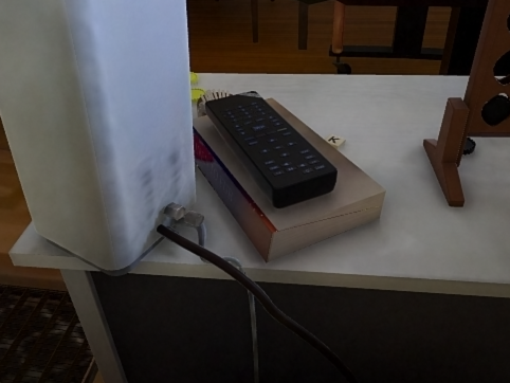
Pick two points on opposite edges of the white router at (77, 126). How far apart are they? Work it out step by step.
Actual span ≈ 12.9 cm
Opposite edges: (8, 144), (191, 98)
Span in pixels = sqrt((191 - 8)^2 + (144 - 98)^2) = 189 px
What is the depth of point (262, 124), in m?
0.411
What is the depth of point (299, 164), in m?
0.357
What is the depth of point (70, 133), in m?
0.271
